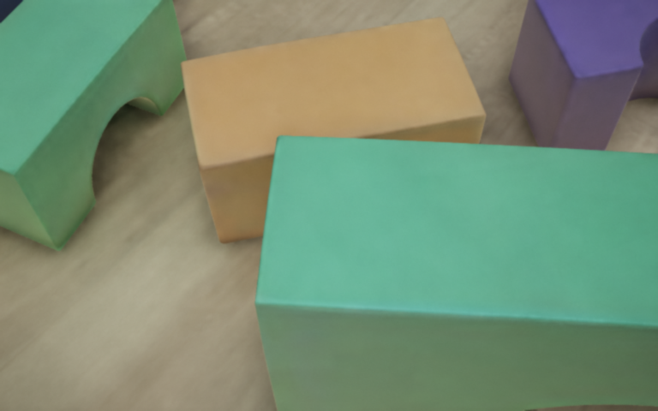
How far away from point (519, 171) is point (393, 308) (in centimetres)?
3.7

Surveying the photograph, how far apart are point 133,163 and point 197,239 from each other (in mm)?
36

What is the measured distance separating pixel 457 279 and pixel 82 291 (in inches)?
4.94

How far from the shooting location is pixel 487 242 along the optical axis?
0.435 ft

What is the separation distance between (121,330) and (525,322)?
122mm

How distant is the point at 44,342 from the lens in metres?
0.206

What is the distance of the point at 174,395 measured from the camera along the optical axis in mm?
198

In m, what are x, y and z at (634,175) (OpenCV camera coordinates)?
(0.056, -0.006, 0.141)

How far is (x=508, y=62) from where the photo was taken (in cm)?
26.2

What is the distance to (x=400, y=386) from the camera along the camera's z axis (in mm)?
154

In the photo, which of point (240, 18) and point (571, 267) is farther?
point (240, 18)

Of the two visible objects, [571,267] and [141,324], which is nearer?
[571,267]

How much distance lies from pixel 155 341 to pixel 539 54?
5.42 inches

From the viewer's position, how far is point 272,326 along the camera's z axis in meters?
0.134

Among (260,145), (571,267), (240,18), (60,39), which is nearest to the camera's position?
(571,267)

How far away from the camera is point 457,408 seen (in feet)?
0.530

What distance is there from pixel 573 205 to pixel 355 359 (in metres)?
0.049

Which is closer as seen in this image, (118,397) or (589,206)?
(589,206)

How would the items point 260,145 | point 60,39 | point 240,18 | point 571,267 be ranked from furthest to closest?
point 240,18 → point 60,39 → point 260,145 → point 571,267

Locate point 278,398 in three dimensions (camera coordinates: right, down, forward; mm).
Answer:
(-11, 42, 165)

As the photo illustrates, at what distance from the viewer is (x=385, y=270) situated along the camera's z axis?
0.130m

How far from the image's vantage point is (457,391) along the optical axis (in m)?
0.154

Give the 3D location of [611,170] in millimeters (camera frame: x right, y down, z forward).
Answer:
(52, -6, 142)
